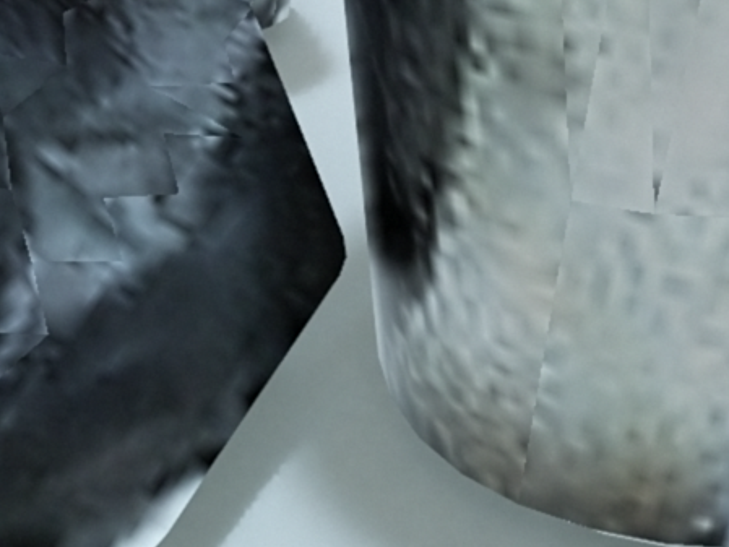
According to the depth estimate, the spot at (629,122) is 21.0cm from the camera.
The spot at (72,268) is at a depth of 25.1cm.
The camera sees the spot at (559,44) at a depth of 20.9cm.
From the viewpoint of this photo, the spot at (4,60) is 25.4cm away.
